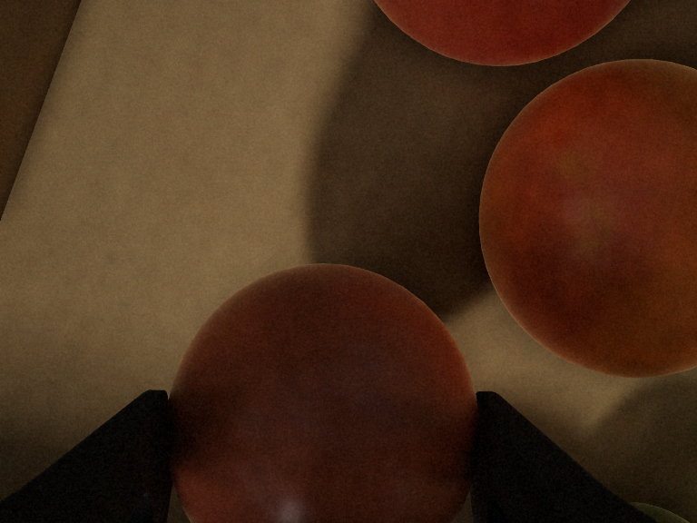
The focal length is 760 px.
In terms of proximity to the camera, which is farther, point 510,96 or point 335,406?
point 510,96

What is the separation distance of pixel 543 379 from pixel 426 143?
5.1cm

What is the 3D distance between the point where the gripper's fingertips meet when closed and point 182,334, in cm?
5.0

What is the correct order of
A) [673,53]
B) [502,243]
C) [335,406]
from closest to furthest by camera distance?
[335,406]
[502,243]
[673,53]

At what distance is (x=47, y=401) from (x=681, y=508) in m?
0.129

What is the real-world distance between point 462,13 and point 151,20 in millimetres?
68

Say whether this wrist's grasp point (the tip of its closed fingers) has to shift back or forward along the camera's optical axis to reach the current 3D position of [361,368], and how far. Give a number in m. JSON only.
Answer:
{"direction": "back", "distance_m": 0.022}

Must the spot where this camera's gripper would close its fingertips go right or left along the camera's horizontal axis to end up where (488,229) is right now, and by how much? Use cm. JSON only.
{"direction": "right", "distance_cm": 2.6}

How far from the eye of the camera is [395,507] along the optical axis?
92mm

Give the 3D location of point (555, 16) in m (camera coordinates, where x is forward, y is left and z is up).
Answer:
(0.107, -0.029, 0.034)

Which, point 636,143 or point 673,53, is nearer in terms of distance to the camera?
point 636,143

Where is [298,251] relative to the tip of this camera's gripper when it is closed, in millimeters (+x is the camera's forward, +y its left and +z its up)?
(36, 6, 26)

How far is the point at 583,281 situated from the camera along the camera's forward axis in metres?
0.106

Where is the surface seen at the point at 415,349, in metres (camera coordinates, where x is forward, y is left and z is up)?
(0.096, -0.008, -0.011)

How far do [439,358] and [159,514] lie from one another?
0.045 meters

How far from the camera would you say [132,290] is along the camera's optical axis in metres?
0.153

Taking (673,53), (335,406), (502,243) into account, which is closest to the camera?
(335,406)

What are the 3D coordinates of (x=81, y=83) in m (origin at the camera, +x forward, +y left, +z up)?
(0.150, 0.052, 0.035)

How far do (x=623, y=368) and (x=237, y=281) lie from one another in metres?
0.074

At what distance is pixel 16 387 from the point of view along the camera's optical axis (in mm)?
157

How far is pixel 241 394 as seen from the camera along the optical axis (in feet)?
0.306

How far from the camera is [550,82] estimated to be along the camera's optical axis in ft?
0.472

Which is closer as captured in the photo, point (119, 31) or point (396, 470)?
point (396, 470)

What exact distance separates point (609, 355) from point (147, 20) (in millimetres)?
104

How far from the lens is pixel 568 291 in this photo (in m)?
0.108

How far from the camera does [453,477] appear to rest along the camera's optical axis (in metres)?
0.097

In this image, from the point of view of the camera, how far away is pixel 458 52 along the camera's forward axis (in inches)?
4.63
